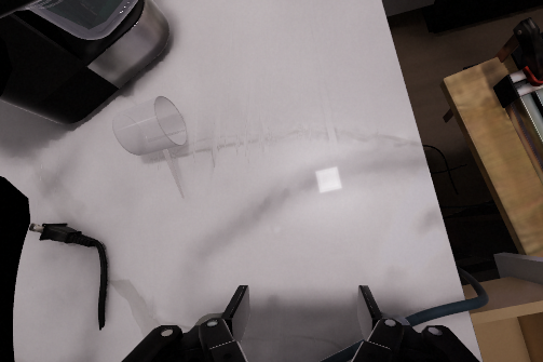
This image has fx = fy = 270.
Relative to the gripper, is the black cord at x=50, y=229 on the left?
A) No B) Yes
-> B
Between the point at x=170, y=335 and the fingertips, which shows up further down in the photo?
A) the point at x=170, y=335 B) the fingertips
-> A
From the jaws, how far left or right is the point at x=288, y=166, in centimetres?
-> left: 1.6 centimetres
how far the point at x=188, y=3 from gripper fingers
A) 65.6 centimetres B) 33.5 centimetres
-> B
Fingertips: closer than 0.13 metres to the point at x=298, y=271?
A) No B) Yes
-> B
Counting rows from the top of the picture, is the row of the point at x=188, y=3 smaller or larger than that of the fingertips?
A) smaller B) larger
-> A
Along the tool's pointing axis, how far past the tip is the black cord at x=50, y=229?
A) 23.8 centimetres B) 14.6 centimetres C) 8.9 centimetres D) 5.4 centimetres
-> C
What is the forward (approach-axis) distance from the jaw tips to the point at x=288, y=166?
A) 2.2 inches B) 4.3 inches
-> B
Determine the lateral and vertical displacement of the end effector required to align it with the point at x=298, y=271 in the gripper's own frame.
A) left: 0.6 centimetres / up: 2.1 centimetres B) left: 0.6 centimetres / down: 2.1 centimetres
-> B
